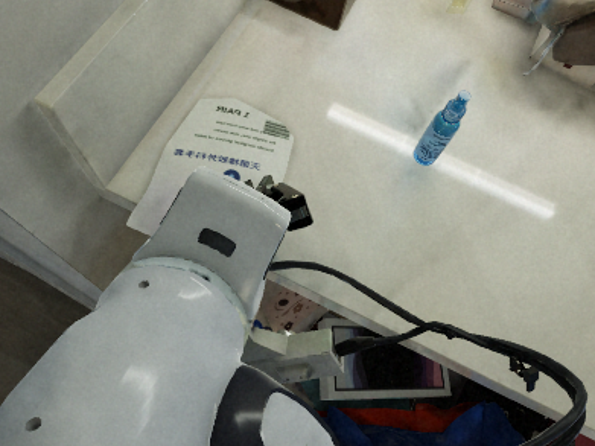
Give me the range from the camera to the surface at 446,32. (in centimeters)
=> Approx. 66.5 cm.
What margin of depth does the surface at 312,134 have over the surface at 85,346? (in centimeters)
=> Approx. 37.5 cm.
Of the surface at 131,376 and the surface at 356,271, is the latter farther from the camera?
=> Yes.
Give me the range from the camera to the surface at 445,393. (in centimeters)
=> Approx. 62.2 cm.
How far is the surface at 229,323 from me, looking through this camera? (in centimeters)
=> Approx. 26.1 cm.
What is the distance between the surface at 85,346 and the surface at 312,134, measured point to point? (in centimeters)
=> Approx. 42.3 cm.
